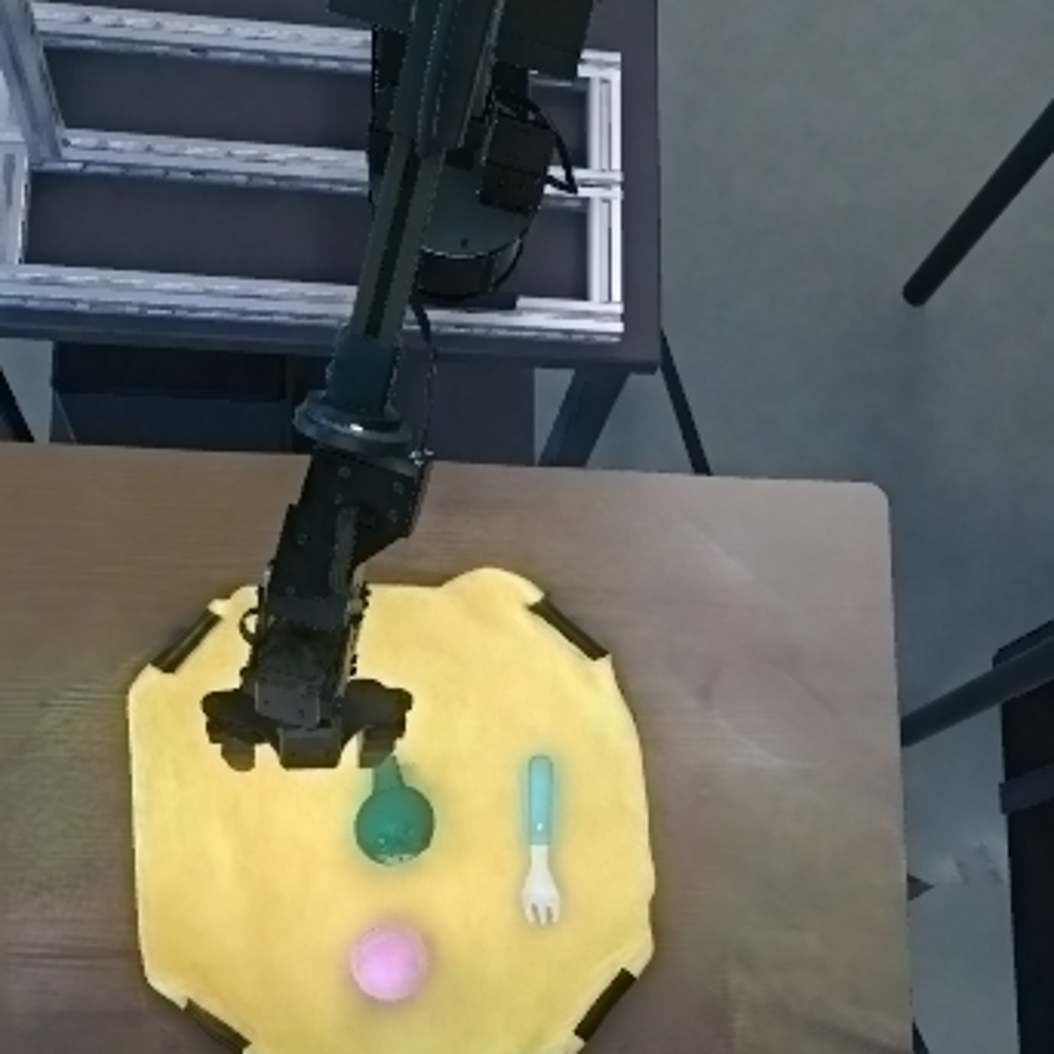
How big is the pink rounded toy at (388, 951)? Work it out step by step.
Real span ~ 4.3 cm
Endpoints: (388, 921), (388, 998)
Apparent span = 998 - 921 = 77 px
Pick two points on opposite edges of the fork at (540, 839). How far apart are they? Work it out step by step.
Real span ~ 9.8 cm
Endpoints: (540, 753), (540, 921)
Apparent span = 921 - 753 = 168 px
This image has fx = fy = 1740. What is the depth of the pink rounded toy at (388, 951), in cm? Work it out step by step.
Distance = focal length * real span / apparent span = 1740 * 4.3 / 77 = 97.2 cm
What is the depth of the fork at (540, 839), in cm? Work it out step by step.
Distance = focal length * real span / apparent span = 1740 * 9.8 / 168 = 101.5 cm
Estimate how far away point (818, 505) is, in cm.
110.0
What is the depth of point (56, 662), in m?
1.00
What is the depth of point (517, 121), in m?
0.93
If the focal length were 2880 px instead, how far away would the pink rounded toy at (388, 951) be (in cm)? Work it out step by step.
Distance = focal length * real span / apparent span = 2880 * 4.3 / 77 = 160.8 cm
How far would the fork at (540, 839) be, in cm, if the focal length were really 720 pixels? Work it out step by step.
Distance = focal length * real span / apparent span = 720 * 9.8 / 168 = 42.0 cm
